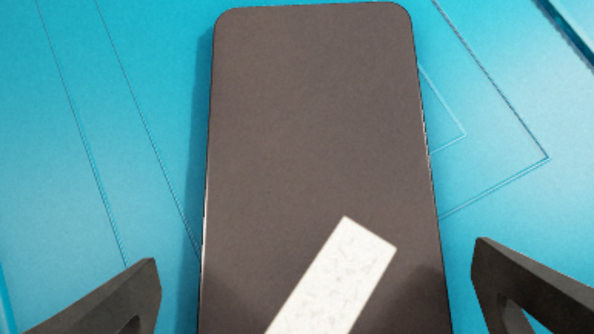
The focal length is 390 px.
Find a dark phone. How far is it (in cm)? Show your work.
Pixel: (277, 302)
Endpoints: (200, 250), (443, 250)
Span in pixels = 443 - 200 = 243 px
True span ≈ 7.5 cm
Distance = focal length × true span / span in pixels = 390 × 7.5 / 243 = 12.0 cm
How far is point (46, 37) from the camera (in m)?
0.16
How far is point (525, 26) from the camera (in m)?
0.16
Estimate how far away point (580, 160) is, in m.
0.14
